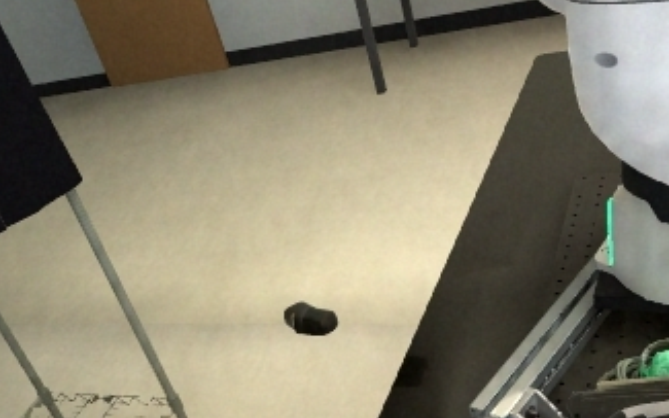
Question: Which of the surface at <5, 60> or the surface at <565, 276> is the shorter distance from the camera?
Answer: the surface at <565, 276>

Question: Range to the surface at <538, 412>?
Answer: about 0.69 m

Question: How far back from the surface at <556, 101> is the surface at <303, 379> along the optical axis?
Answer: about 0.65 m

Question: Let me know the depth of the surface at <583, 157>.
Answer: about 1.18 m

Question: How far from the camera would you say the surface at <527, 153> is?
Answer: about 1.25 m

